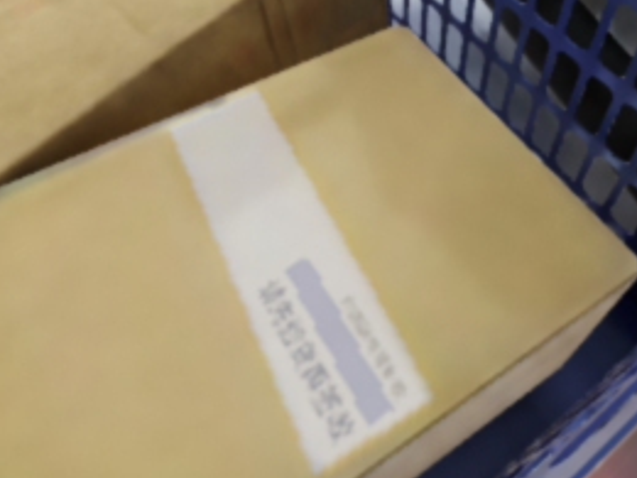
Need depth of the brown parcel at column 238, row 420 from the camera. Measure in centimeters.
20.9 cm.
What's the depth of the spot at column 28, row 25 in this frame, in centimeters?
28.7 cm.
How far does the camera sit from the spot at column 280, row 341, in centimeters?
21.7 cm.
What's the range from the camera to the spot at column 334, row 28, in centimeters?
34.4 cm.
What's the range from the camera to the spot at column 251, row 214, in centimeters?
23.9 cm.
